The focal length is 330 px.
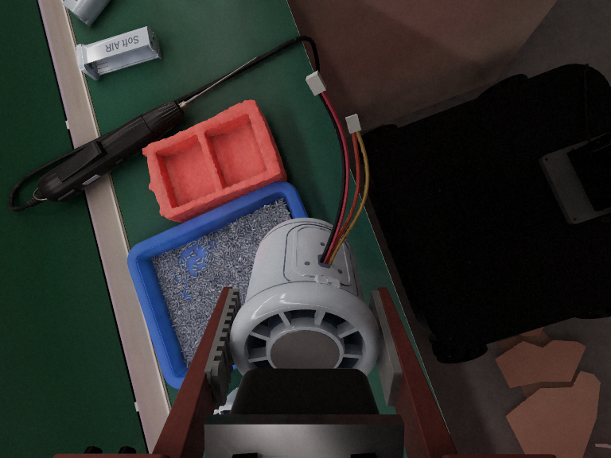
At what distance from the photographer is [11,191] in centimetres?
45.2

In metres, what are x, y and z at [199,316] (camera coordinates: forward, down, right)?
(0.397, 0.106, -0.128)

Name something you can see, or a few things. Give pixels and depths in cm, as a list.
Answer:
- light grey housing (120, 47): 42.6 cm
- black corded screwdriver (107, 149): 40.4 cm
- red foam tray (201, 186): 40.3 cm
- blue screw tray (258, 199): 37.8 cm
- white cylinder (325, 296): 10.8 cm

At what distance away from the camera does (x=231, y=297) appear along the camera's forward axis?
0.133 meters

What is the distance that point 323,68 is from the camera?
740 mm

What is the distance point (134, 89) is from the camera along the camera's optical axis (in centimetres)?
44.9

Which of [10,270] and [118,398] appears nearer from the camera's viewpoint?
[118,398]

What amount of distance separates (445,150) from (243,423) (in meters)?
0.867

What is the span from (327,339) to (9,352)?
52.4 cm

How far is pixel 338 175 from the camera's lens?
39.8 cm

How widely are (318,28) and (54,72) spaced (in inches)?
17.24

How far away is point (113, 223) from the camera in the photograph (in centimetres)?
43.0

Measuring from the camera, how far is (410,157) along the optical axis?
32.14 inches

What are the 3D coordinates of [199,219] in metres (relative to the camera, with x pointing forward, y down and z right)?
(0.385, -0.012, -0.124)

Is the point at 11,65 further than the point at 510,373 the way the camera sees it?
No

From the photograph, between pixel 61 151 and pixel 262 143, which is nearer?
pixel 262 143

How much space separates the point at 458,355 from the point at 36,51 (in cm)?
108.9

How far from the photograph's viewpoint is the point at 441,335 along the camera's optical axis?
0.763 m
